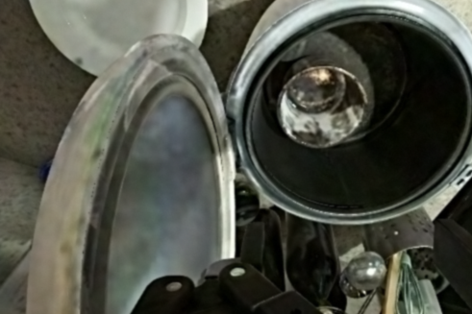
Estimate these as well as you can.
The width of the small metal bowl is 0.11 m.
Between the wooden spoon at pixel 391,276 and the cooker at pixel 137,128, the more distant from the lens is the wooden spoon.
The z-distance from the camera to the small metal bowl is 0.49 m.
